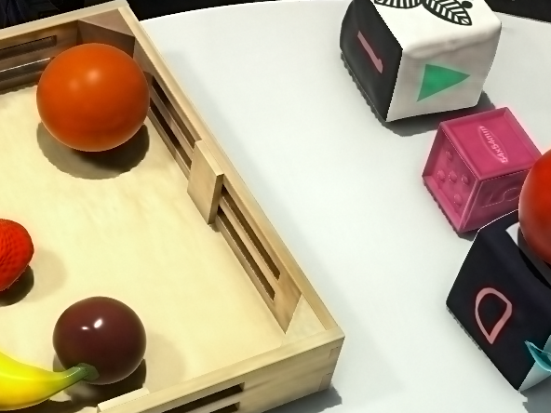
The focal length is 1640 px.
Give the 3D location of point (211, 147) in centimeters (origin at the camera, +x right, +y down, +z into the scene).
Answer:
(-4.0, -3.7, 102.8)

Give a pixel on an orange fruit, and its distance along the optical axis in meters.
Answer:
(106, 84), 1.027 meters

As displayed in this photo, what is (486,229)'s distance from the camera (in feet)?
3.229

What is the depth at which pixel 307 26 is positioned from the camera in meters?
1.191

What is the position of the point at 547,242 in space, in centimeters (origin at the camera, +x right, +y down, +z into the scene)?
(15.6, 2.1, 94.0)

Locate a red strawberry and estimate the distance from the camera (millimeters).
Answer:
[2,262], 965 millimeters

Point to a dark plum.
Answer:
(106,320)

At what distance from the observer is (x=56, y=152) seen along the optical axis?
1.070 meters

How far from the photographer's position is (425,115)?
3.780ft

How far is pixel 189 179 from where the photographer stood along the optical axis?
1.055 m

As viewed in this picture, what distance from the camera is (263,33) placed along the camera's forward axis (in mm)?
1180

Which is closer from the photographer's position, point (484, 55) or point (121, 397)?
point (121, 397)

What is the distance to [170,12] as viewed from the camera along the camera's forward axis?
2.253 meters

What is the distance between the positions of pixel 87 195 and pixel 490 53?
0.291 metres

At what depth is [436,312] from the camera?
1.042 metres

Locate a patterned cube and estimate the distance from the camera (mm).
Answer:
(388, 29), 1090 mm

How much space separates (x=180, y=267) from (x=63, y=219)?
8.0cm

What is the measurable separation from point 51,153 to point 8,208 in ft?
0.179

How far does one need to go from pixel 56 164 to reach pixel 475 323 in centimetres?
28.8

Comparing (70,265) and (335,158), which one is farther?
(335,158)

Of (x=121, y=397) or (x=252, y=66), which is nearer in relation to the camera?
(x=121, y=397)
